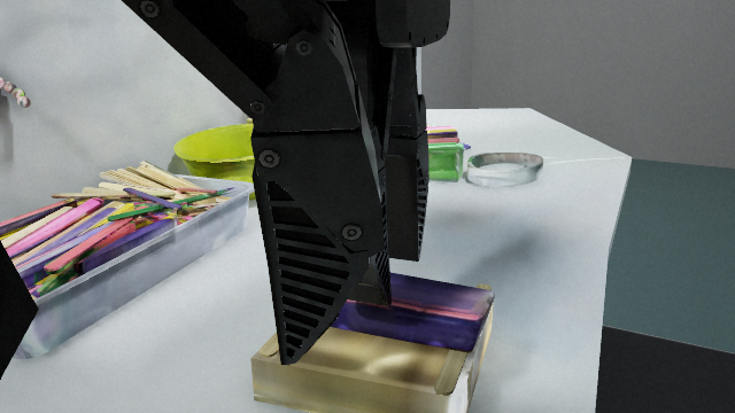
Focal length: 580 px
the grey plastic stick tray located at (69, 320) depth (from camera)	383 millimetres
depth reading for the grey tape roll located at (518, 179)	629 millimetres
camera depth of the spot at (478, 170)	634 millimetres
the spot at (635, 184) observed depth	1916 millimetres
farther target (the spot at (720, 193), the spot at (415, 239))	The spot at (720, 193)
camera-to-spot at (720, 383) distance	514 millimetres
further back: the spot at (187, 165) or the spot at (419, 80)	The spot at (419, 80)
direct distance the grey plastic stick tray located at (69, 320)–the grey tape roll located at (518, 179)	447 millimetres
